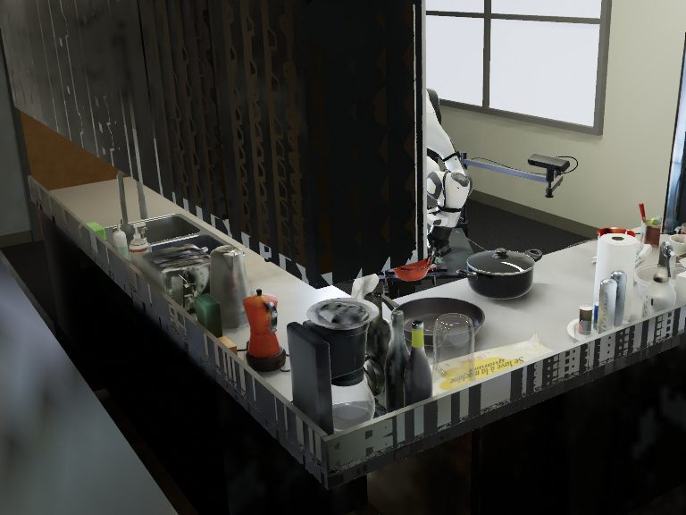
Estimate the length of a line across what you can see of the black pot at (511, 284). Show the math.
True size ≈ 23.4 cm
Edges: (468, 281), (532, 283)
Apparent size = √((532 - 468)² + (283 - 281)²) = 64 px
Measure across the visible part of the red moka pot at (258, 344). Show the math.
True size ≈ 21.1 cm
Edges: (259, 288), (263, 356)
Apparent size = √((263 - 259)² + (356 - 288)²) = 68 px
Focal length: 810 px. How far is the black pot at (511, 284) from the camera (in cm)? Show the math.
Depth = focal length × true size / apparent size = 810 × 23.4 / 64 = 296.2 cm
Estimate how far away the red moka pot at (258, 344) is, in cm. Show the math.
Depth = focal length × true size / apparent size = 810 × 21.1 / 68 = 251.3 cm
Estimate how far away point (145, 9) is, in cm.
238.4
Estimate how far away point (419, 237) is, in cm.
194.7
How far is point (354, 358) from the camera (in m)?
2.05
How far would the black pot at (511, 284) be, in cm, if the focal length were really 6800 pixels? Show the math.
Depth = focal length × true size / apparent size = 6800 × 23.4 / 64 = 2486.2 cm
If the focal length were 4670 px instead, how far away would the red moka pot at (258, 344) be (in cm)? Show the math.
Depth = focal length × true size / apparent size = 4670 × 21.1 / 68 = 1449.1 cm
